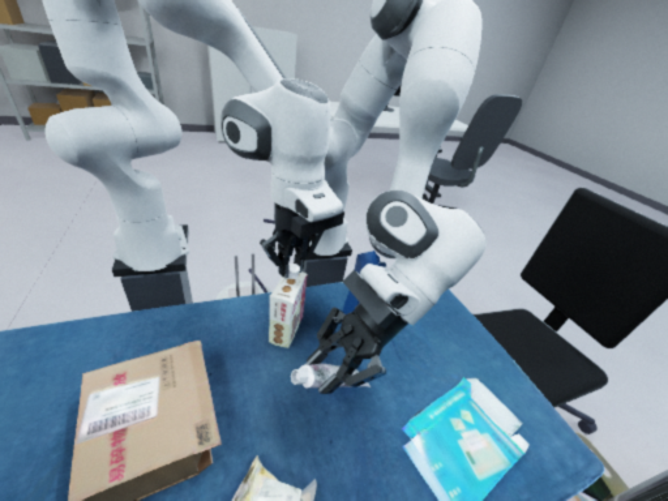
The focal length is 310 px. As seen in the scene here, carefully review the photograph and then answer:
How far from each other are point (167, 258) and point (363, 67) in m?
0.685

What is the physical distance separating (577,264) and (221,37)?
1.287m

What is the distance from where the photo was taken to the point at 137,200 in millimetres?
712

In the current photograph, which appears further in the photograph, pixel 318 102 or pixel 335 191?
pixel 335 191

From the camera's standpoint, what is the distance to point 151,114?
65.9 centimetres

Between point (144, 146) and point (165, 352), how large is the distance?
1.439 ft

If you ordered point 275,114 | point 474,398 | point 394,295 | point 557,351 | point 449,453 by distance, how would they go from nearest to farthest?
point 394,295
point 275,114
point 449,453
point 474,398
point 557,351

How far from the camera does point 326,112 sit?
0.439 metres

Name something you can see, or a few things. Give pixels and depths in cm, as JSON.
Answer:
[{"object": "blue flattened carton", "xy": [445, 437], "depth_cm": 58.2}, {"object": "cookie box", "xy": [285, 316], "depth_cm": 64.4}, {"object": "white squeeze tube", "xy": [300, 376], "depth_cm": 45.5}, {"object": "brown cardboard box", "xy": [154, 418], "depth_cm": 48.1}]

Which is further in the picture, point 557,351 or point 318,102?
point 557,351

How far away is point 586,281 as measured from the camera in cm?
108.9

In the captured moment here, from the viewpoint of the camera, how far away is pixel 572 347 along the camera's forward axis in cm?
117.3

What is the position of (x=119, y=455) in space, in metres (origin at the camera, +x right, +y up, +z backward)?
(-0.303, -0.290, -0.435)

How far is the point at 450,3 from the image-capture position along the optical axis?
1.531 ft

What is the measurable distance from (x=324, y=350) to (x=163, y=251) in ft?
1.832

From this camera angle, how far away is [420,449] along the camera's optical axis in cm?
55.8

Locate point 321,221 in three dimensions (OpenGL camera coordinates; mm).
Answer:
(-20, 47, -494)

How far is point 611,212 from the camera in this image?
1002 millimetres
